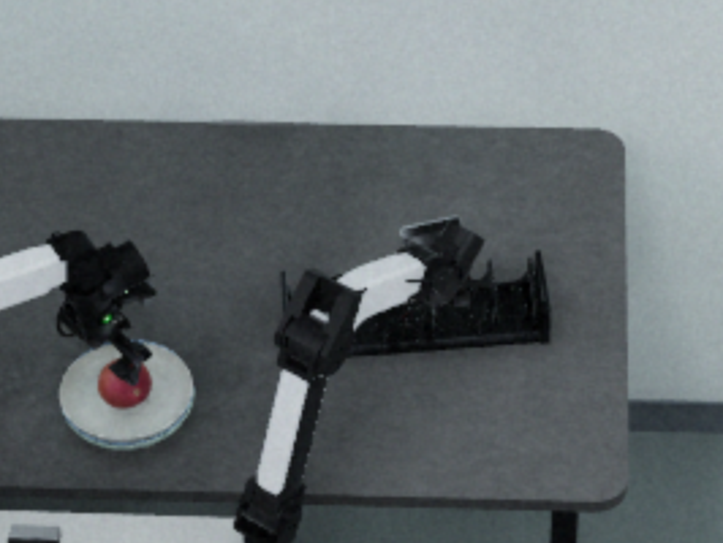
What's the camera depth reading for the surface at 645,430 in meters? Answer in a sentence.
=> It's roughly 4.91 meters from the lens.
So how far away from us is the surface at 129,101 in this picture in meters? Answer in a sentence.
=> I'd estimate 4.40 meters.
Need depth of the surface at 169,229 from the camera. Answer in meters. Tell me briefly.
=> Roughly 4.25 meters from the viewpoint.
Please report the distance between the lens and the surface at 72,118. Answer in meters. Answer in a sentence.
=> Its depth is about 4.44 meters.
